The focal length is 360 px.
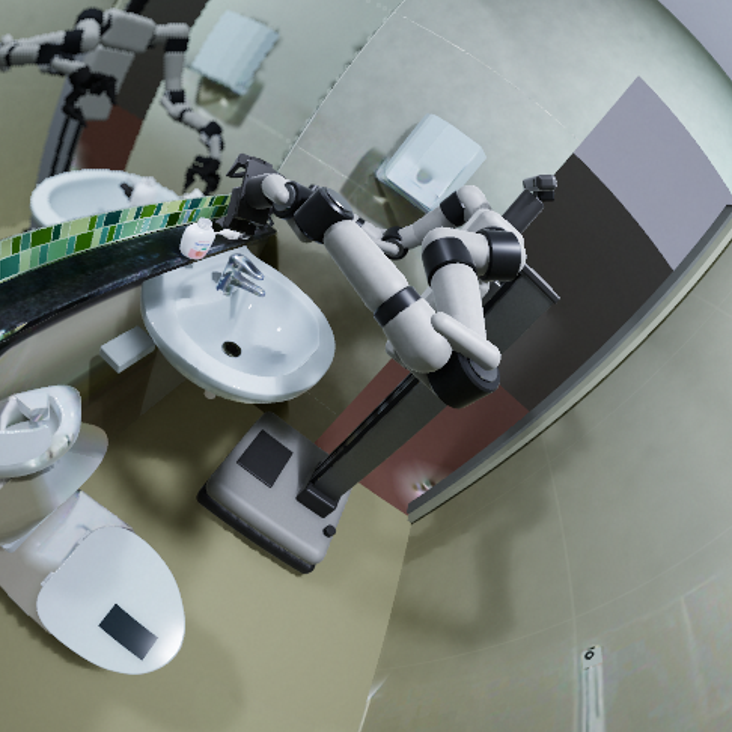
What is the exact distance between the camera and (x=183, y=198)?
2.590ft

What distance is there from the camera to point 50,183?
38.7 cm

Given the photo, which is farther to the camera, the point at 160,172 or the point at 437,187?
the point at 437,187

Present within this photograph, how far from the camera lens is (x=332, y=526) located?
46.12 inches

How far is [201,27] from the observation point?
0.400 m

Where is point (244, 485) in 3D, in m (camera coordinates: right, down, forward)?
(-0.401, 0.397, 1.113)

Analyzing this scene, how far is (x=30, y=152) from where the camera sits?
31.0 cm

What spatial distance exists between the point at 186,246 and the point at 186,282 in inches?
4.32

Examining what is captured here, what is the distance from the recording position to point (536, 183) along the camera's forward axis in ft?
1.993

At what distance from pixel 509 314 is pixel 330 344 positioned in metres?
0.535

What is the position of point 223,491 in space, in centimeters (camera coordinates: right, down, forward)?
(-45.6, 40.3, 105.6)

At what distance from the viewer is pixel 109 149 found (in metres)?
0.461

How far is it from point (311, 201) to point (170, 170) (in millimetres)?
503

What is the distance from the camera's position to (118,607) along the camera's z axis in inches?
19.52

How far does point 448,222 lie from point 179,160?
0.698 metres

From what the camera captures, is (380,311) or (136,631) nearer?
(380,311)

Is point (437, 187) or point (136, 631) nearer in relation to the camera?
point (136, 631)
